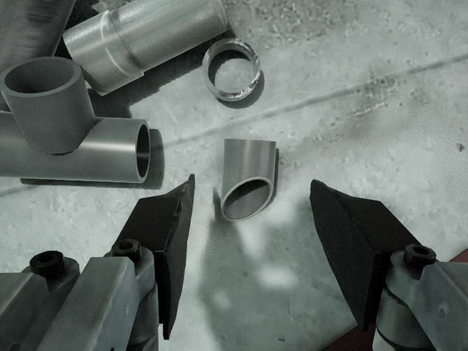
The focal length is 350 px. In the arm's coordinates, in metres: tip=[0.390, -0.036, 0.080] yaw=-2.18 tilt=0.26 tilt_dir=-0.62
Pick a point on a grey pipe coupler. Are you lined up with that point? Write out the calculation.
Grey pipe coupler: at (141, 27)
Spot straight below the gripper: (246, 178)
Gap right in the image: about -0.043 m
Gap up in the image: about 0.058 m
Image right, in the arm's axes = (cos(yaw), sin(yaw)) = (cos(-2.18), sin(-2.18)) = (-0.572, -0.820)
Image up, in the arm's axes = (-sin(yaw), cos(yaw)) = (0.820, -0.572)
Move = gap right * image right + gap up * image up = -0.043 * (-0.572, -0.820) + 0.058 * (0.820, -0.572) = (0.072, 0.002) m
New position = tip + move = (0.390, -0.036) + (0.072, 0.002) = (0.462, -0.034) m
Length of the move = sqrt(0.072^2 + 0.002^2) = 0.072 m
Lined up (within 0.02 m)? 0.072 >= 0.02, so no
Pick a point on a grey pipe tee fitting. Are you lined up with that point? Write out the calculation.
Grey pipe tee fitting: at (105, 147)
Spot straight below the gripper: (246, 178)
Gap right in the image: about -0.056 m
Gap up in the image: about 0.012 m
Image right, in the arm's axes = (cos(yaw), sin(yaw)) = (cos(-2.18), sin(-2.18)) = (-0.572, -0.820)
Image up, in the arm's axes = (-sin(yaw), cos(yaw)) = (0.820, -0.572)
Move = gap right * image right + gap up * image up = -0.056 * (-0.572, -0.820) + 0.012 * (0.820, -0.572) = (0.042, 0.039) m
New position = tip + move = (0.390, -0.036) + (0.042, 0.039) = (0.432, 0.003) m
Length of the move = sqrt(0.042^2 + 0.039^2) = 0.057 m
Lined up (within 0.02 m)? 0.057 >= 0.02, so no
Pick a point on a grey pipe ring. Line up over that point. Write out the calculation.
Grey pipe ring: at (212, 53)
Spot straight below the gripper: (246, 178)
Gap right in the image: about -0.016 m
Gap up in the image: about 0.053 m
Image right, in the arm's axes = (cos(yaw), sin(yaw)) = (cos(-2.18), sin(-2.18)) = (-0.572, -0.820)
Image up, in the arm's axes = (-sin(yaw), cos(yaw)) = (0.820, -0.572)
Move = gap right * image right + gap up * image up = -0.016 * (-0.572, -0.820) + 0.053 * (0.820, -0.572) = (0.053, -0.017) m
New position = tip + move = (0.390, -0.036) + (0.053, -0.017) = (0.443, -0.053) m
Length of the move = sqrt(0.053^2 + (-0.017)^2) = 0.056 m
Already lined up (within 0.02 m)? 0.056 >= 0.02, so no
